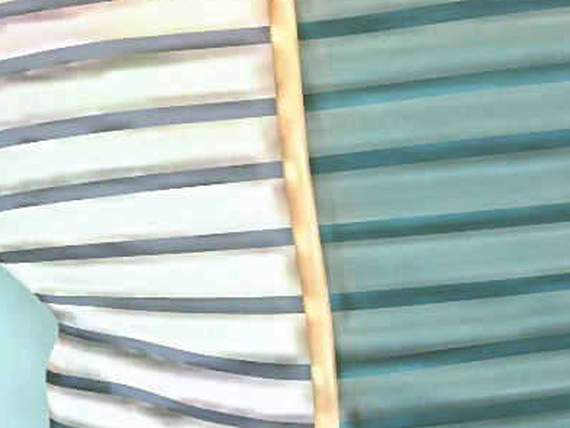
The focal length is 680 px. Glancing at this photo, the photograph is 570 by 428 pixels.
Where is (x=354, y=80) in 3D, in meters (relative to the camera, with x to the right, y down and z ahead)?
(0.025, -0.051, 0.262)

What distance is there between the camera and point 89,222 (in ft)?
0.95

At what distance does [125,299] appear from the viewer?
0.30m

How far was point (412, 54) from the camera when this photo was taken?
0.26m

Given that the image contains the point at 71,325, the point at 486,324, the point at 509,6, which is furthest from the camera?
the point at 71,325

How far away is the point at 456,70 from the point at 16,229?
201mm

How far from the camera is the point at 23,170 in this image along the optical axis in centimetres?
29.2

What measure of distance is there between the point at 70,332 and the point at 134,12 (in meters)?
0.15

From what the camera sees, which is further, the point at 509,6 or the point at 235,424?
the point at 235,424

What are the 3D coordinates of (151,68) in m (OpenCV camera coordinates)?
(-0.054, -0.059, 0.271)

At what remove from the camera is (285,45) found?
25.8cm

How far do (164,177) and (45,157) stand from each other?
56 millimetres

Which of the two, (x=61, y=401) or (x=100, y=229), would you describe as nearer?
(x=100, y=229)

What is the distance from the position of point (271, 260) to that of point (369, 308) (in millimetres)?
43

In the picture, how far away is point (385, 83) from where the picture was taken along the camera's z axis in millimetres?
262

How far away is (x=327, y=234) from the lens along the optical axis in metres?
0.27

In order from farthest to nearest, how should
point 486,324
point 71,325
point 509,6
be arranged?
point 71,325
point 486,324
point 509,6

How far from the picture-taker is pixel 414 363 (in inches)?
11.09

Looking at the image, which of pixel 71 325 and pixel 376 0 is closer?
pixel 376 0

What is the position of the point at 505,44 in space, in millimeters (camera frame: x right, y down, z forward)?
(80, -62, 259)

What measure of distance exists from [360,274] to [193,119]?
0.09m

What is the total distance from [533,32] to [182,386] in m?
0.20

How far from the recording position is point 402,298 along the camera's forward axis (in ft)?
0.90
